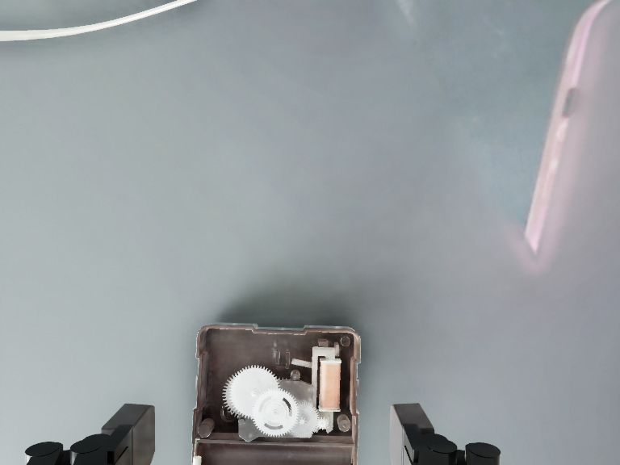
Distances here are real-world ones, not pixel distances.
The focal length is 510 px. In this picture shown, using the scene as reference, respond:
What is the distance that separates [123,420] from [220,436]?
0.045 m

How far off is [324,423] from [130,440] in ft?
0.206

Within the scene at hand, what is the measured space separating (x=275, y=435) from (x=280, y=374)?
0.020m

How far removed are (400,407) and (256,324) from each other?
0.195 feet

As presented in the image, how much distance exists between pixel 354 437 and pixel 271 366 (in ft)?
0.121

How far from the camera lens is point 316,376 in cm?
17.3

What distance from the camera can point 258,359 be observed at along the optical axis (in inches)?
7.15

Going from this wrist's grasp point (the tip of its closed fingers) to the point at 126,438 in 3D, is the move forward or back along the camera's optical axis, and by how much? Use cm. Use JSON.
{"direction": "back", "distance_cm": 2.4}

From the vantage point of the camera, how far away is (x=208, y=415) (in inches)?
7.06

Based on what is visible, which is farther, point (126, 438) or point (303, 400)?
point (303, 400)

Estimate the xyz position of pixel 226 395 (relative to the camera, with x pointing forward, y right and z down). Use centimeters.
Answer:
(17.7, -2.9, 5.6)

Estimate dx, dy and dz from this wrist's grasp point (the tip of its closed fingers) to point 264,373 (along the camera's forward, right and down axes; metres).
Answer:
(0.016, -0.004, -0.012)

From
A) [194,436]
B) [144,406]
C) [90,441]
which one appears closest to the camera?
[90,441]

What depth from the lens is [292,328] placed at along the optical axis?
0.598ft

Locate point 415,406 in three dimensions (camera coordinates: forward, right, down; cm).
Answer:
(14.7, 3.0, 5.0)

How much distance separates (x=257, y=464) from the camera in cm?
17.8

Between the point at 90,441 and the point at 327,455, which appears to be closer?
the point at 90,441

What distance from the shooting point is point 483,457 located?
119 mm

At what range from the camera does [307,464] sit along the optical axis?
17.8 cm

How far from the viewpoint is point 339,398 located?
17.2 cm

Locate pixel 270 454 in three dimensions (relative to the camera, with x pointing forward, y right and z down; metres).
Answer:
(0.178, -0.014, 0.077)

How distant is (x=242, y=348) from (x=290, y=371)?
0.061 ft

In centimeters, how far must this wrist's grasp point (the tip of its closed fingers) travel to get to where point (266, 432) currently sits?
1.5

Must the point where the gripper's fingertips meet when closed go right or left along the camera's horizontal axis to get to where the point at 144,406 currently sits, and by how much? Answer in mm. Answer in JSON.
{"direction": "left", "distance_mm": 36}

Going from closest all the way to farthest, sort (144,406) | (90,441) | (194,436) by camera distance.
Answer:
(90,441)
(144,406)
(194,436)

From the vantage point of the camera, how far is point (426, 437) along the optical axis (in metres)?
0.128

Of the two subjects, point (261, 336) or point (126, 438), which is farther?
point (261, 336)
